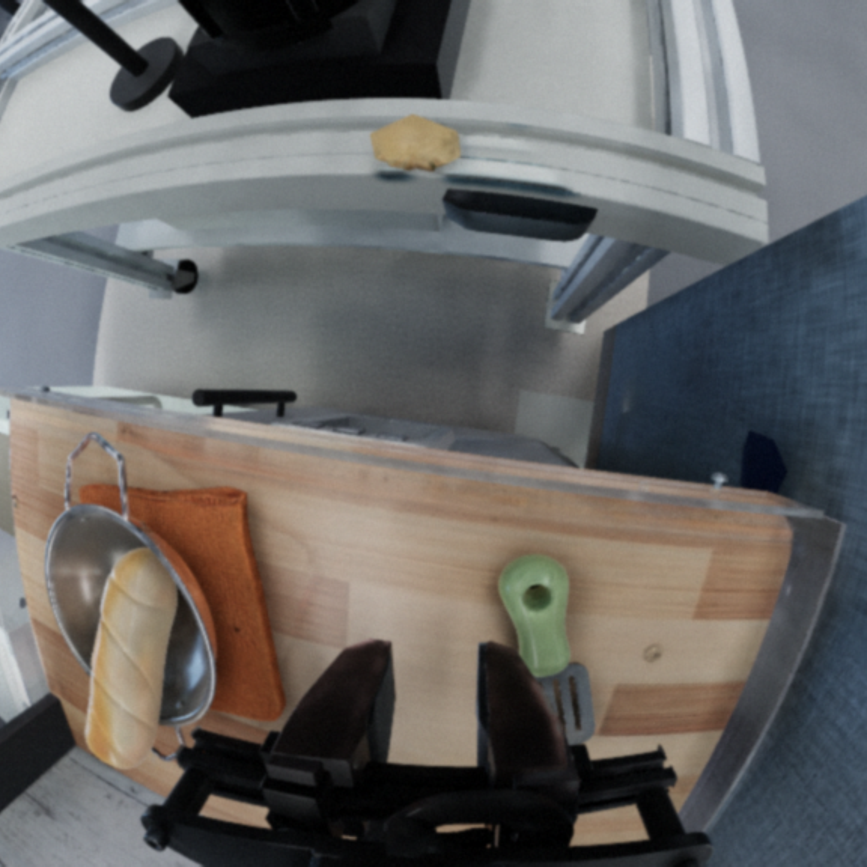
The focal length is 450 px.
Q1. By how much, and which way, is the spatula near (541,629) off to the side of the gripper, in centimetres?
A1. right: 3.2 centimetres

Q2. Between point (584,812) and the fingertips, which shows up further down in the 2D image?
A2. point (584,812)

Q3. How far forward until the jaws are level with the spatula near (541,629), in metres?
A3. 0.026 metres

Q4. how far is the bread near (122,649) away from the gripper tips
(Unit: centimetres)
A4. 11.9 centimetres

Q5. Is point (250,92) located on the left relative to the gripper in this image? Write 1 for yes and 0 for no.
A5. 1

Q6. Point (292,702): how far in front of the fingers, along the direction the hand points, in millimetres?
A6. 47 millimetres

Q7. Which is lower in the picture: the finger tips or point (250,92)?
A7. the finger tips

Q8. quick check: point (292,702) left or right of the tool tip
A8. left

